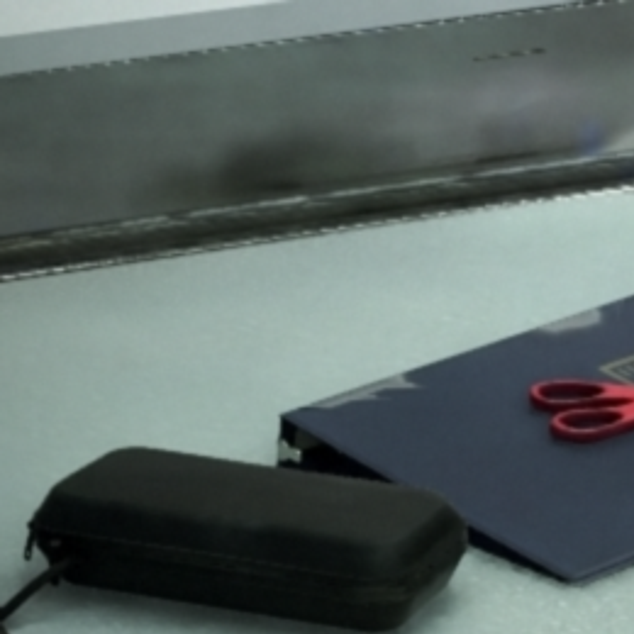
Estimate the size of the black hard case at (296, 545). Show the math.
Real size ~ 23.7 cm
Edge pixels: (39, 507), (455, 569)
Size in the image = sqrt((455 - 39)**2 + (569 - 507)**2) = 421 px
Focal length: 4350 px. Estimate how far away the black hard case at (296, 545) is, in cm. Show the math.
Distance from the camera = focal length * real size / size in the image = 4350 * 23.7 / 421 = 244.9 cm
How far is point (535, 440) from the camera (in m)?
2.56
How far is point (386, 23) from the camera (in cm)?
309.6
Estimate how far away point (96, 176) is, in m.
3.06
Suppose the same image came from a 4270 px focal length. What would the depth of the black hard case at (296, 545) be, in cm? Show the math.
Distance from the camera = focal length * real size / size in the image = 4270 * 23.7 / 421 = 240.4 cm
